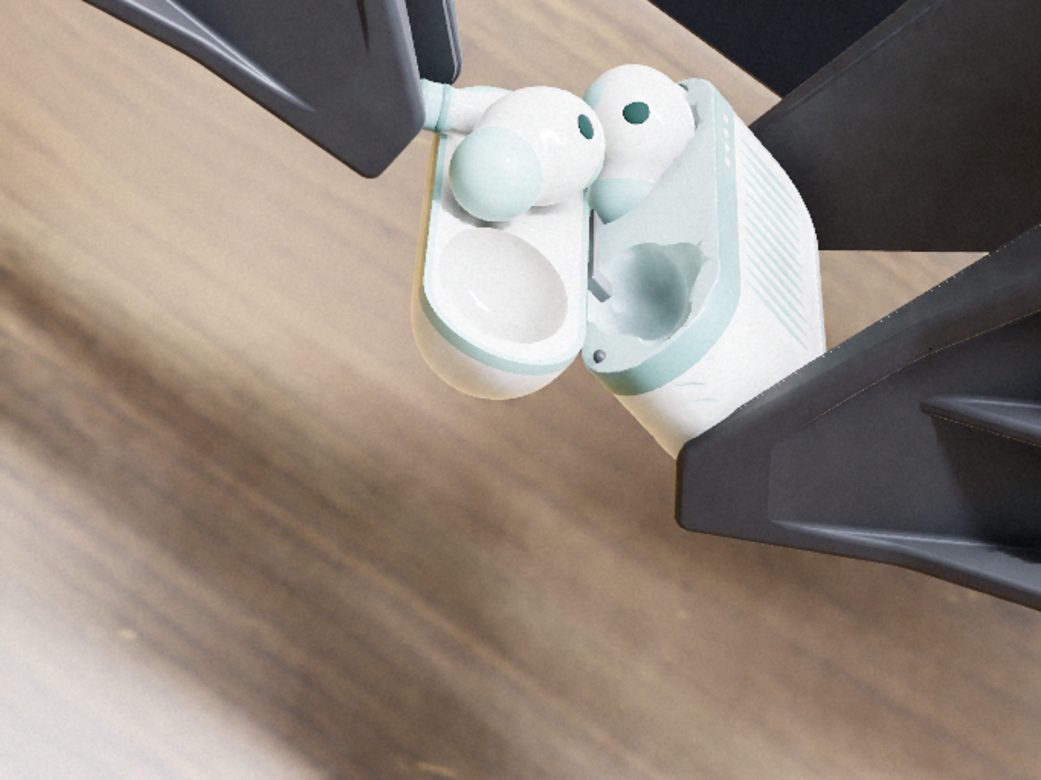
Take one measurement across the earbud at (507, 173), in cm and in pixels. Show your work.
Real span ≈ 1.7 cm
Endpoints: (505, 221), (513, 91)
Span in the image = √((513 - 505)² + (221 - 91)²) = 130 px
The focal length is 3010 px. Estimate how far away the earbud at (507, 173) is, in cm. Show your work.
Depth = focal length · real span / span in the image = 3010 · 1.7 / 130 = 39.4 cm
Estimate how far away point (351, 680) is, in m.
0.457
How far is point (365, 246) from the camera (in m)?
0.492
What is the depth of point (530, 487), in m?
0.484
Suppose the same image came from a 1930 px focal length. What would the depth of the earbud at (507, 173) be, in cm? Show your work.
Depth = focal length · real span / span in the image = 1930 · 1.7 / 130 = 25.2 cm
